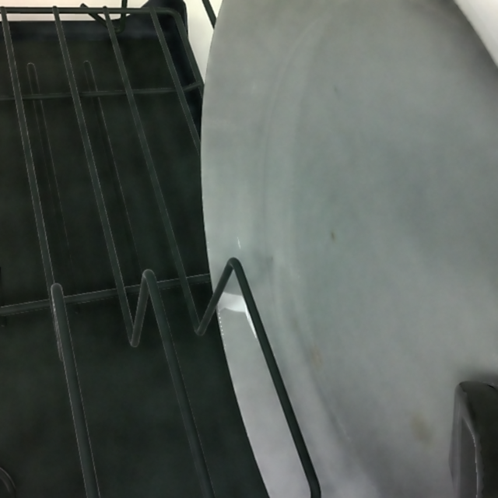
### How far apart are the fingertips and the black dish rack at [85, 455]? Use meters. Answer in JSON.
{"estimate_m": 0.103}

